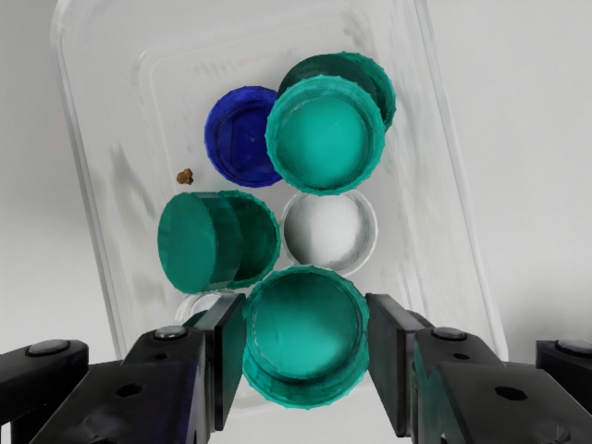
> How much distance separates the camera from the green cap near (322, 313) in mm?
112
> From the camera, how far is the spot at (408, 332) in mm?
72
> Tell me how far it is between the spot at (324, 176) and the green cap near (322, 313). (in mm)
49
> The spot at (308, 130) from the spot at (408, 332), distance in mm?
83
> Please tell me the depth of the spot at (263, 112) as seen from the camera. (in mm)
154
